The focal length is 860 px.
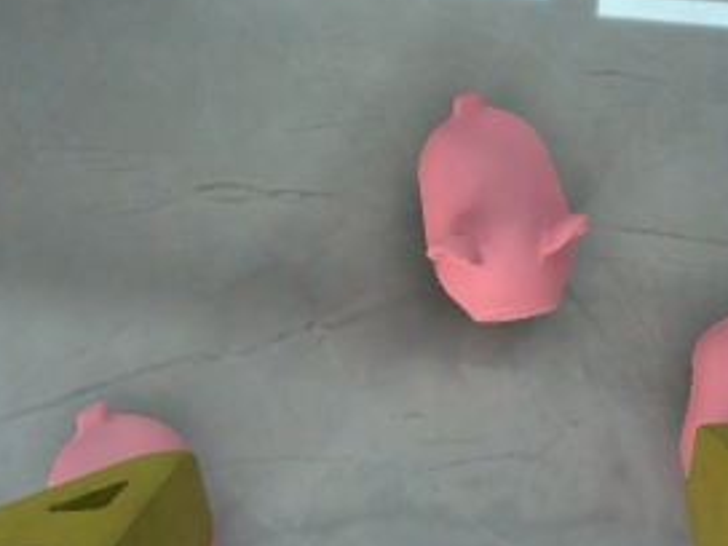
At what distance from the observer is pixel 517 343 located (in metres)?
0.192

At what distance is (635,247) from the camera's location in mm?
193

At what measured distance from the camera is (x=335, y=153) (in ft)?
0.673

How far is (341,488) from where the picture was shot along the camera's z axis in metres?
0.190

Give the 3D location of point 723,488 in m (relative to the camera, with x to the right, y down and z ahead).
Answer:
(0.035, 0.021, 0.082)

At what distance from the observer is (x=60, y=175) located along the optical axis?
21.1cm

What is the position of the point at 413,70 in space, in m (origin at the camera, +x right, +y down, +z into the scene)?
(0.012, -0.049, 0.207)

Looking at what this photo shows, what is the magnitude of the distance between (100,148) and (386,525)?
0.112 m

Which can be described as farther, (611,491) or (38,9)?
(38,9)

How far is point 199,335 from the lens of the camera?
200 millimetres

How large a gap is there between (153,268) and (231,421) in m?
0.040

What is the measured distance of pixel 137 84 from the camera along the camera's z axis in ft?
0.702

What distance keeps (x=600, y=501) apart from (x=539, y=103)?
0.092 m

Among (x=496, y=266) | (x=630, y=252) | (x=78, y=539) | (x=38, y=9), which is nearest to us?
(x=78, y=539)

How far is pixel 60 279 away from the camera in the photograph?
8.11 inches

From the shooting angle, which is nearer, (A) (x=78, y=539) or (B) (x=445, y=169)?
(A) (x=78, y=539)

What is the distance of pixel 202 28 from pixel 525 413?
0.122 meters
